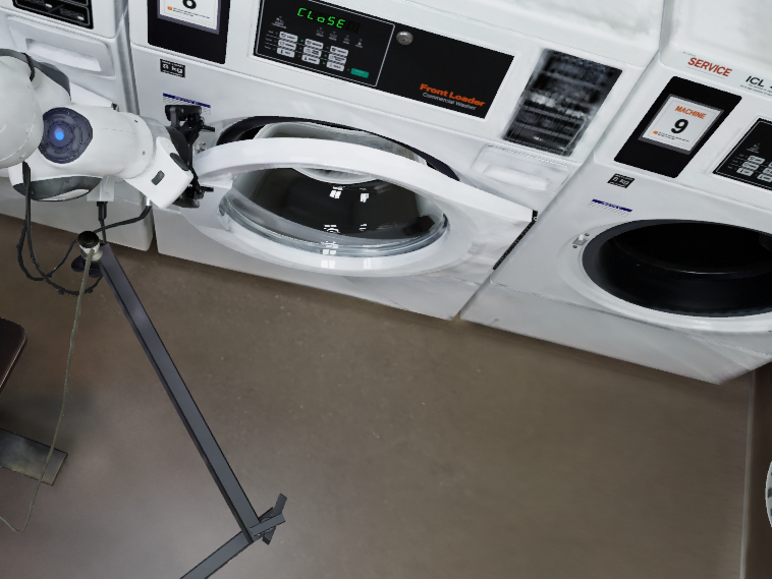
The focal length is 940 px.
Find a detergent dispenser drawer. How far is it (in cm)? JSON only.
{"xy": [58, 50], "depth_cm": 139.5}
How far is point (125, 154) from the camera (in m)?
1.199
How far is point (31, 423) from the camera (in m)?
1.988
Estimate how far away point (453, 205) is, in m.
1.533
